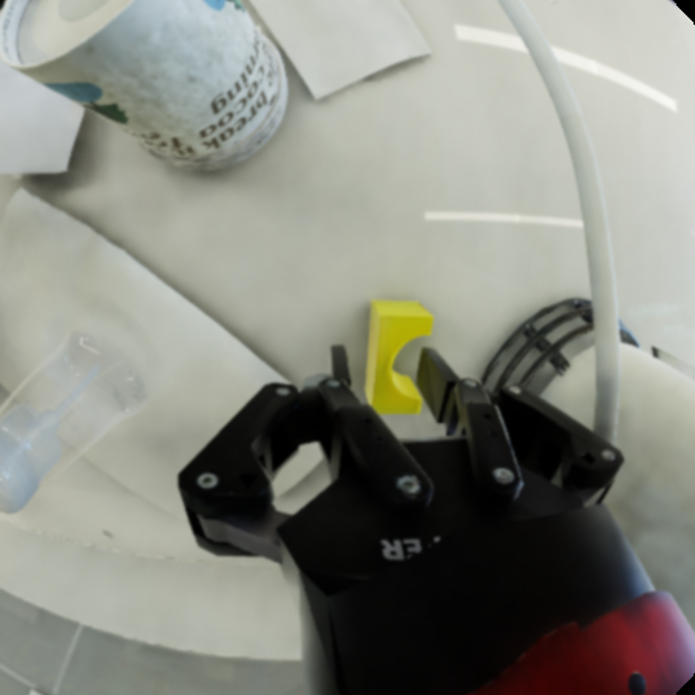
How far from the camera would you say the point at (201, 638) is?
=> 21.5 centimetres
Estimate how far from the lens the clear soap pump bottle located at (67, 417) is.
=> 13.5 centimetres
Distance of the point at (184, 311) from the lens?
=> 18.6 centimetres
